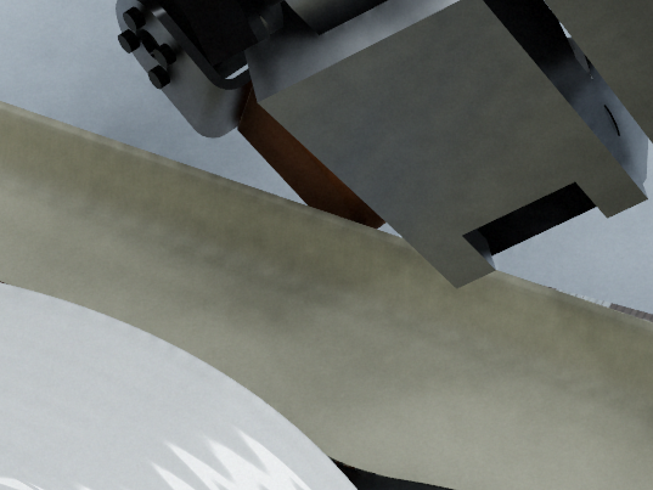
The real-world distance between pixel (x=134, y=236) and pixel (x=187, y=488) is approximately 11.4 cm.
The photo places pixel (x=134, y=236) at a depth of 41.3 cm.
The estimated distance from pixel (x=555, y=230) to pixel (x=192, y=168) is 9.6 cm.
